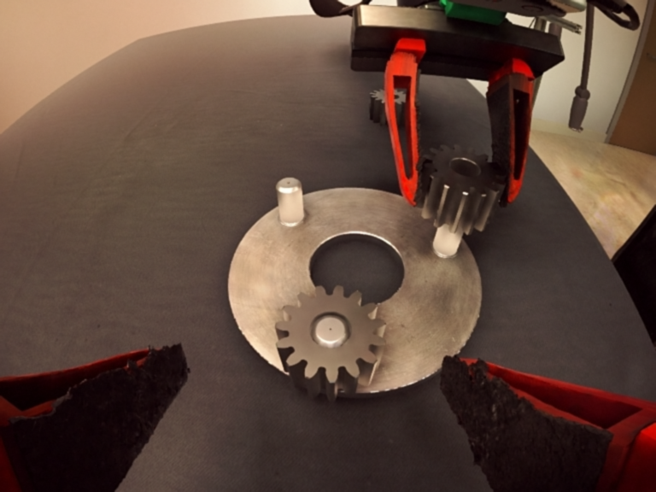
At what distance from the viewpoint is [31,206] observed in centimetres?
23.6

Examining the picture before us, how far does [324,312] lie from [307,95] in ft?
1.019

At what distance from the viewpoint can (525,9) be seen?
0.087 meters

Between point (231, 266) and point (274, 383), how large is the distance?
0.226 feet

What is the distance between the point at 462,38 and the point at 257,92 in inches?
12.15

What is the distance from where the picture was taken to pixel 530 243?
0.196 meters

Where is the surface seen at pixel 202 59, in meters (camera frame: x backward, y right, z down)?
(-0.526, -0.235, -0.350)

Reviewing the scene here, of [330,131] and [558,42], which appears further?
[330,131]

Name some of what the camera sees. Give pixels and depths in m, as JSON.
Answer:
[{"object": "silver planetary gear", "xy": [292, 332], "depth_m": 0.120}]

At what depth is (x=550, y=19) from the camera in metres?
0.727

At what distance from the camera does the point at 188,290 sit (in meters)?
0.173

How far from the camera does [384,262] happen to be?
187 mm

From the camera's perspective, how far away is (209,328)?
158 millimetres

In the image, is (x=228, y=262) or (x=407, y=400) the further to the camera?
(x=228, y=262)

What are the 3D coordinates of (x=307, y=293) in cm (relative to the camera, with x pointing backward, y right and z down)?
(-16.3, -1.0, 2.3)

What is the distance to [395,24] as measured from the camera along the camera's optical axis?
0.118 metres

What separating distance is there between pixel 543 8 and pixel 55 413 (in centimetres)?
16.2

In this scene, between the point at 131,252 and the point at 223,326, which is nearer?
the point at 223,326
